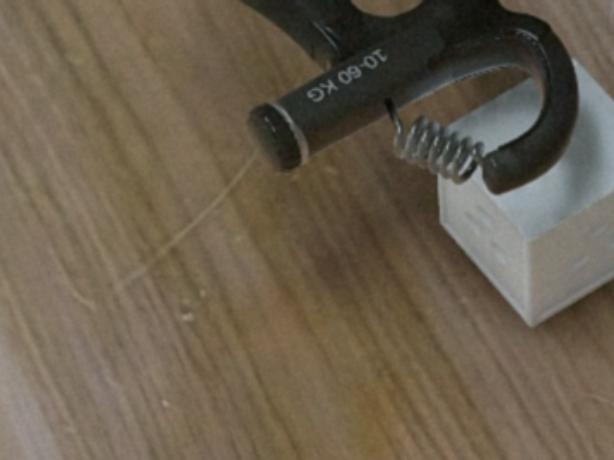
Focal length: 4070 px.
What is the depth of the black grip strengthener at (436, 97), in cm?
124.7
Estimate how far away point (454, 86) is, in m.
1.372
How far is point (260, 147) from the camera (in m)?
1.248
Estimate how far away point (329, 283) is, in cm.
133.1
